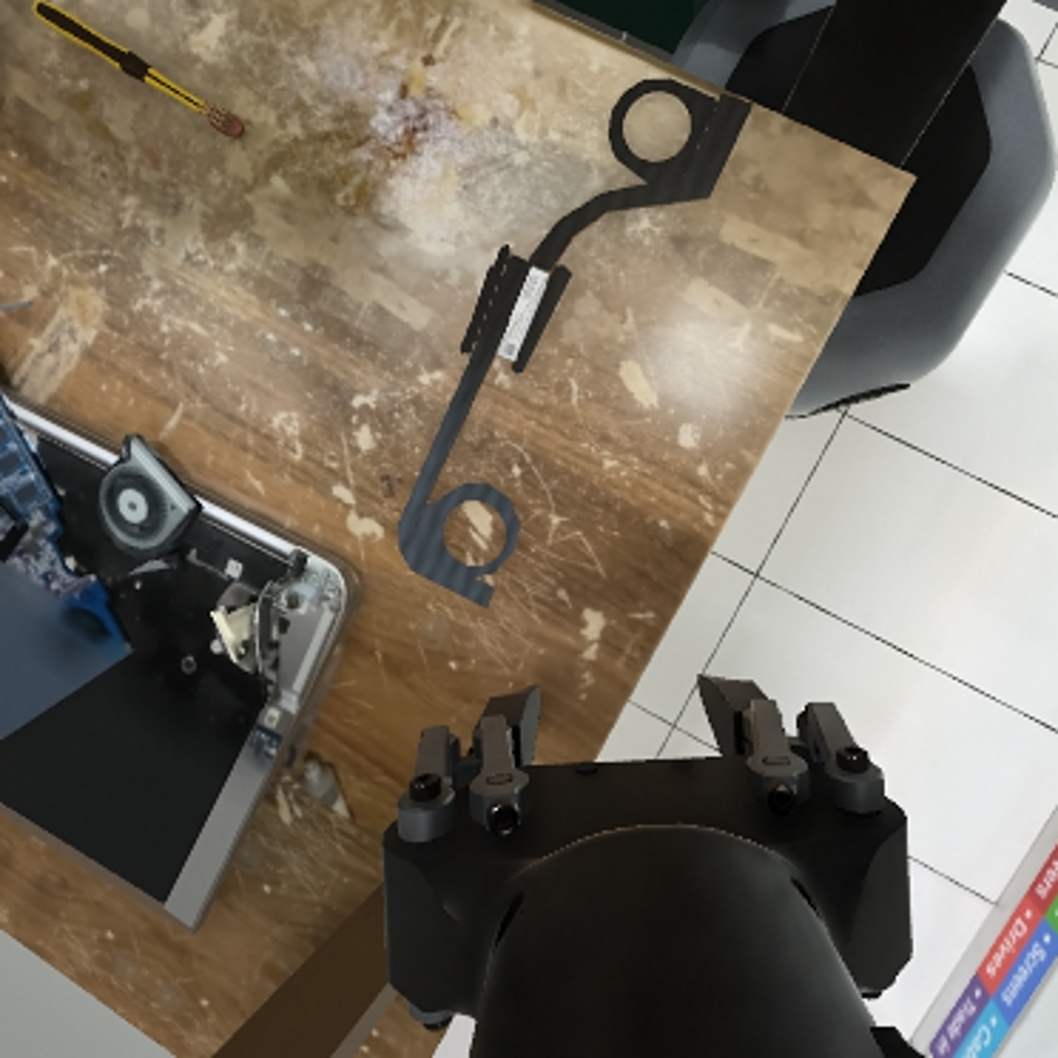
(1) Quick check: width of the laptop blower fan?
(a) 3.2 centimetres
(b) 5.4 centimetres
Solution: b
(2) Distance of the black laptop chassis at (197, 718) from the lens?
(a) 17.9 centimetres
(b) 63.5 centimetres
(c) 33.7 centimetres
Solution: c
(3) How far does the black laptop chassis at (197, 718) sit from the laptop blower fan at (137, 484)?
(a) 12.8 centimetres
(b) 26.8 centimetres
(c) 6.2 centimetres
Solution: a
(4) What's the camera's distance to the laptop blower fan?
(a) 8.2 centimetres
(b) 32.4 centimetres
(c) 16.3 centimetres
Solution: b
